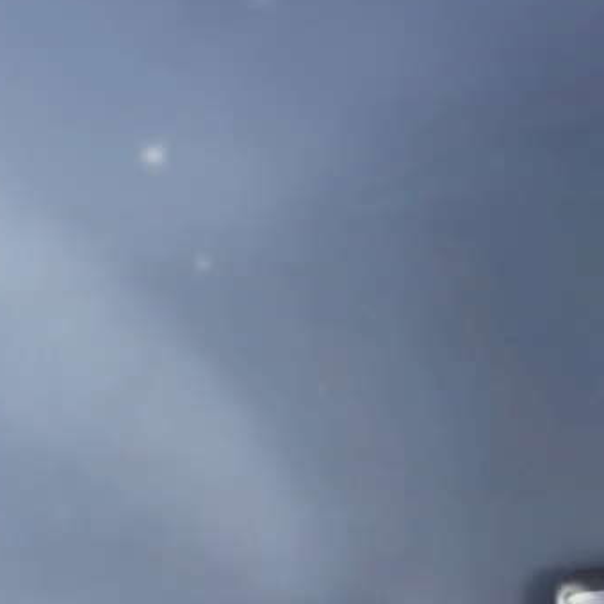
The distance from the camera to point (302, 449) is 3.8 inches.
From the lens, point (109, 435) is about 3.8 inches away.
The distance between the lens and point (597, 319) is 3.7 inches.
The distance between the camera and point (537, 351) comes out to 3.7 inches.
Measured from the camera, point (164, 52) is 3.4 inches away.
Point (587, 232) lies at roughly 3.6 inches from the camera.
